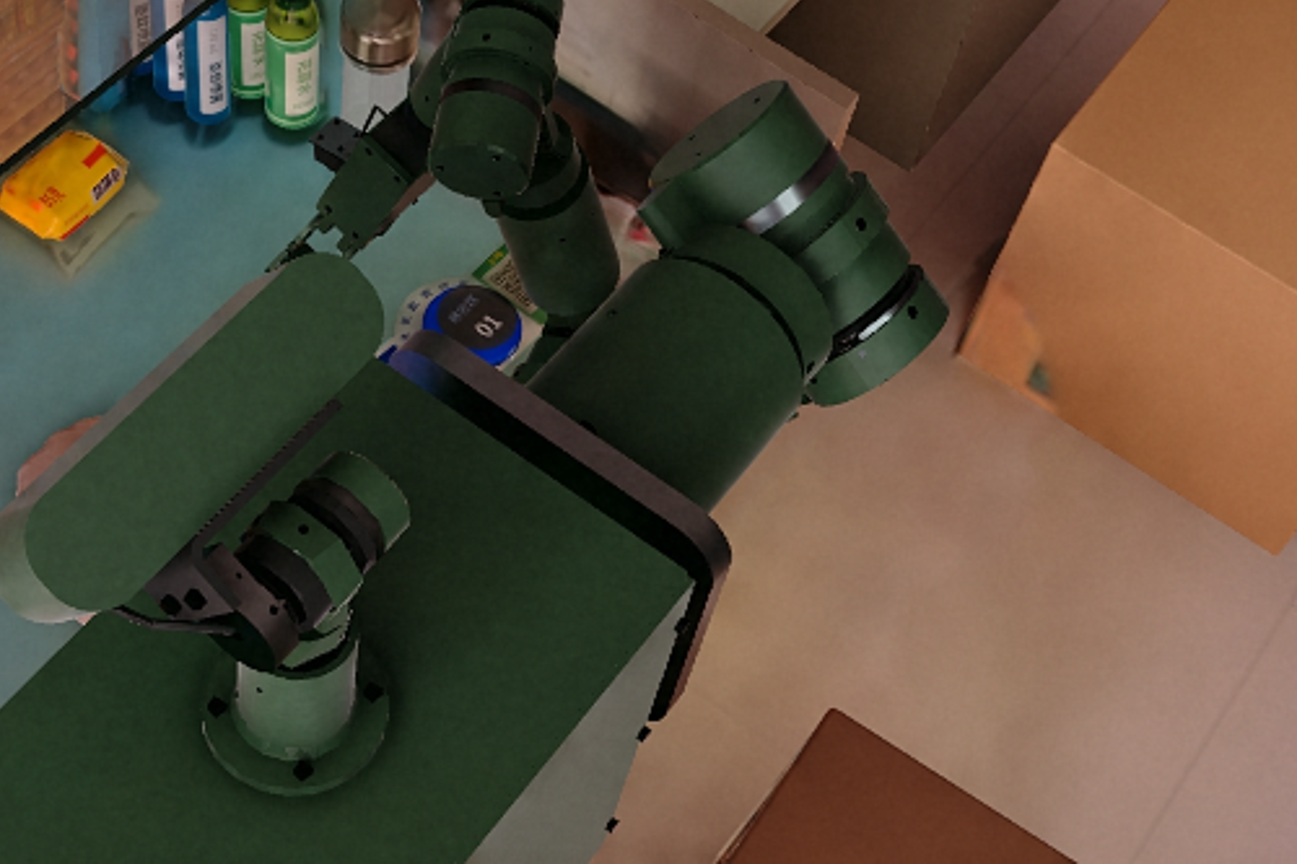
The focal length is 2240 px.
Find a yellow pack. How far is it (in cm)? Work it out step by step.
Location: (63, 167)
Edges: (23, 222), (103, 143)
Size in pixels = √((103 - 23)² + (222 - 143)²) = 112 px
Actual size ≈ 9.4 cm
Distance = focal length × actual size / size in pixels = 2240 × 9.4 / 112 = 188.0 cm
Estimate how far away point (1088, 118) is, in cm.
234.7
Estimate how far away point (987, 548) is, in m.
2.49
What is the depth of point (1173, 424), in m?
2.50
